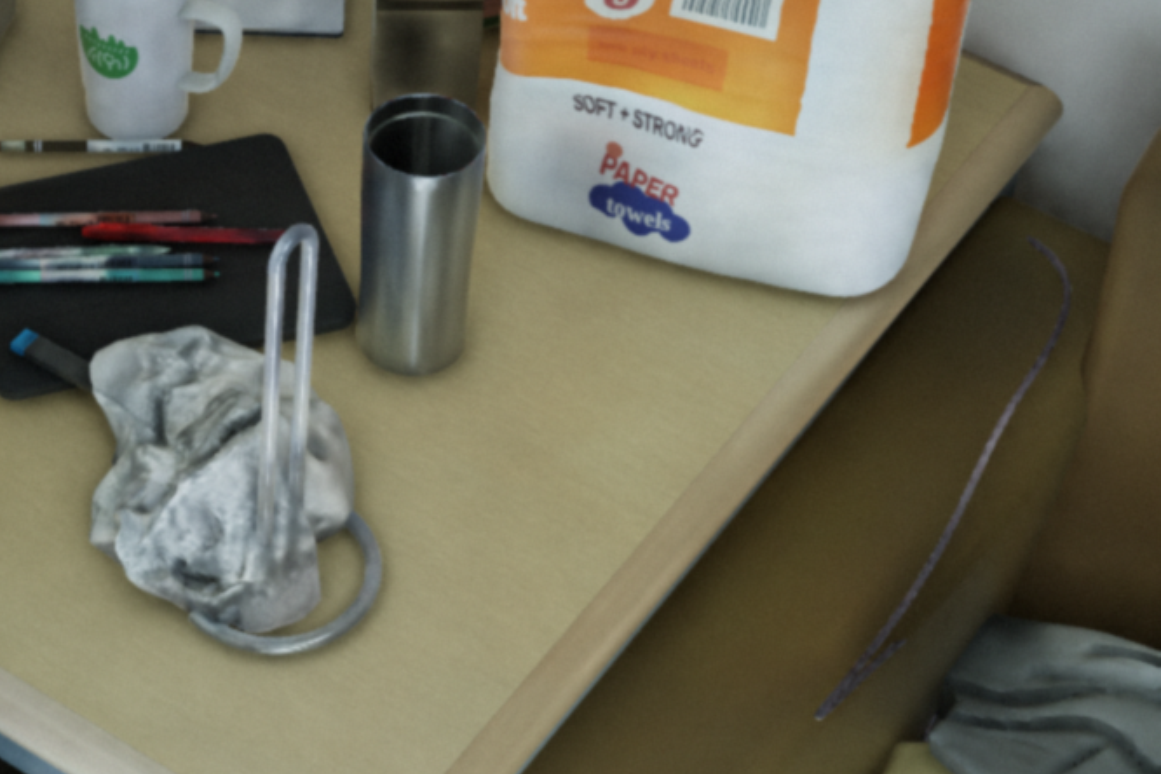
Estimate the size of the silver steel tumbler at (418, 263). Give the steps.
Real size ~ 19.6 cm
Endpoints: (413, 376), (426, 94)
Size in the image = sqrt((426 - 413)**2 + (376 - 94)**2) = 282 px
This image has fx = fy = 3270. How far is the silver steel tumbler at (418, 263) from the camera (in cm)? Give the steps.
Distance from the camera = focal length * real size / size in the image = 3270 * 19.6 / 282 = 227.3 cm
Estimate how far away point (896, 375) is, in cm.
231.5
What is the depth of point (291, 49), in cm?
241.4
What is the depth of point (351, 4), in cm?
244.8
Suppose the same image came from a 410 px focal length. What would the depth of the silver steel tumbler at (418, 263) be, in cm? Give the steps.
Distance from the camera = focal length * real size / size in the image = 410 * 19.6 / 282 = 28.5 cm
